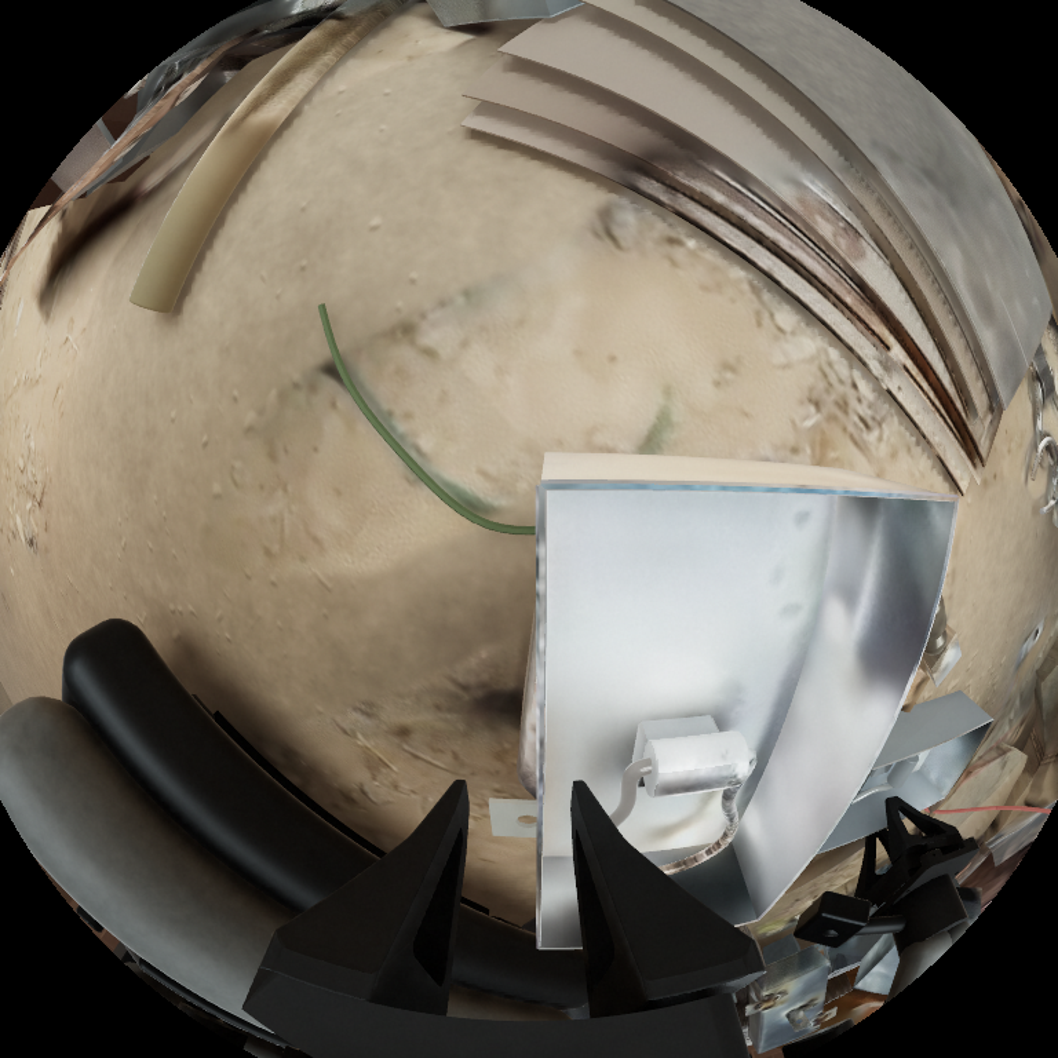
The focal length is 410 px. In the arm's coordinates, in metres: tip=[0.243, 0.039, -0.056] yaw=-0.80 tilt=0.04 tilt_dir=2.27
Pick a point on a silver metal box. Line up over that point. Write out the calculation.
Silver metal box: at (650, 624)
Going straight down, the gripper lands at: (525, 720)
Error right in the picture ≈ 0.040 m
Error up in the picture ≈ 0.044 m
Picture right, in the arm's axes = (cos(yaw), sin(yaw)) = (cos(-0.80), sin(-0.80)) = (0.697, -0.717)
Picture up, in the arm's axes = (-sin(yaw), cos(yaw)) = (0.717, 0.697)
Move = error right × picture right + error up × picture up = 0.040 × (0.697, -0.717) + 0.044 × (0.717, 0.697) = (0.059, 0.002) m
New position = tip + move = (0.243, 0.039) + (0.059, 0.002) = (0.302, 0.041) m
Distance to move = √(0.059² + 0.002²) = 0.059 m
Already lined up (within 0.02 m)? 0.059 ≥ 0.02, so no
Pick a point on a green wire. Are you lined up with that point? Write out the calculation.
Green wire: at (437, 488)
Going straight down, the gripper lands at: (525, 720)
Error right in the picture ≈ -0.042 m
Error up in the picture ≈ 0.077 m
Picture right, in the arm's axes = (cos(yaw), sin(yaw)) = (cos(-0.80), sin(-0.80)) = (0.697, -0.717)
Picture up, in the arm's axes = (-sin(yaw), cos(yaw)) = (0.717, 0.697)
Move = error right × picture right + error up × picture up = -0.042 × (0.697, -0.717) + 0.077 × (0.717, 0.697) = (0.026, 0.084) m
New position = tip + move = (0.243, 0.039) + (0.026, 0.084) = (0.269, 0.123) m
Distance to move = √(0.026² + 0.084²) = 0.088 m
Lined up (within 0.02 m)? 0.088 ≥ 0.02, so no
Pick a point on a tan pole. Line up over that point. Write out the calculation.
Tan pole: at (210, 192)
Going straight down, the gripper lands at: (525, 720)
Error right in the picture ≈ -0.184 m
Error up in the picture ≈ 0.261 m
Picture right, in the arm's axes = (cos(yaw), sin(yaw)) = (cos(-0.80), sin(-0.80)) = (0.697, -0.717)
Picture up, in the arm's axes = (-sin(yaw), cos(yaw)) = (0.717, 0.697)
Move = error right × picture right + error up × picture up = -0.184 × (0.697, -0.717) + 0.261 × (0.717, 0.697) = (0.059, 0.314) m
New position = tip + move = (0.243, 0.039) + (0.059, 0.314) = (0.302, 0.353) m
Distance to move = √(0.059² + 0.314²) = 0.319 m
Already lined up (within 0.02 m)? 0.319 ≥ 0.02, so no
